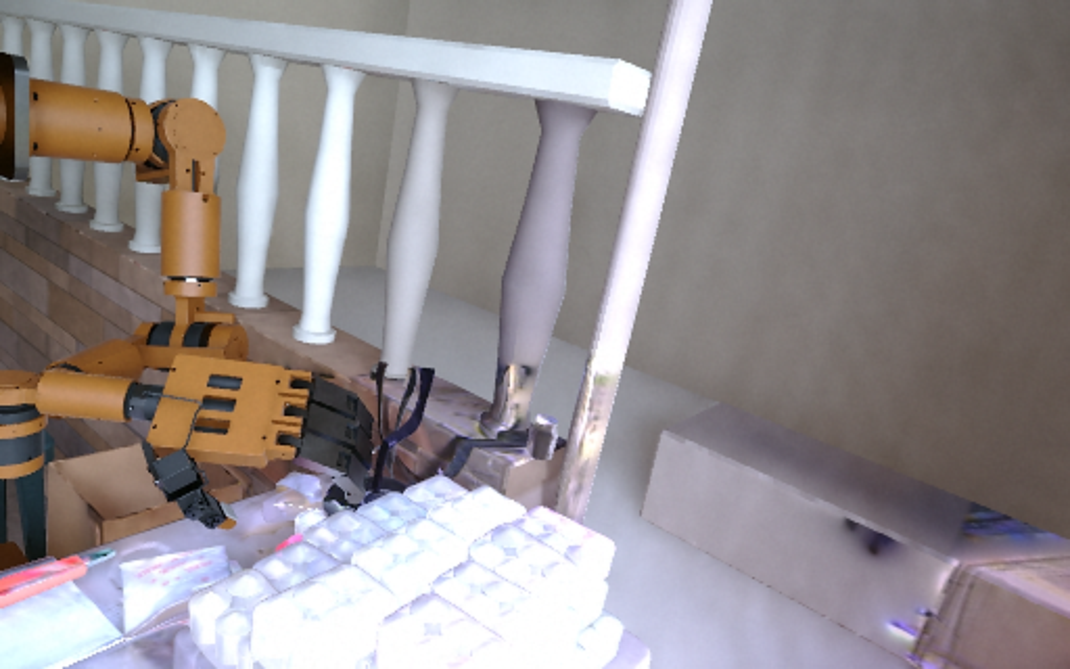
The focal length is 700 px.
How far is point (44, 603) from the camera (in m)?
0.741
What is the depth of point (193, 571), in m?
0.812
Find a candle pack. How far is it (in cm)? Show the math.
Location: (475, 594)
Endpoints: (453, 566), (543, 645)
Size in pixels = √((543 − 453)² + (645 − 566)²) = 120 px
Real size ≈ 11.6 cm
Distance = focal length × real size / size in pixels = 700 × 11.6 / 120 = 67.7 cm
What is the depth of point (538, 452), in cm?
102.4
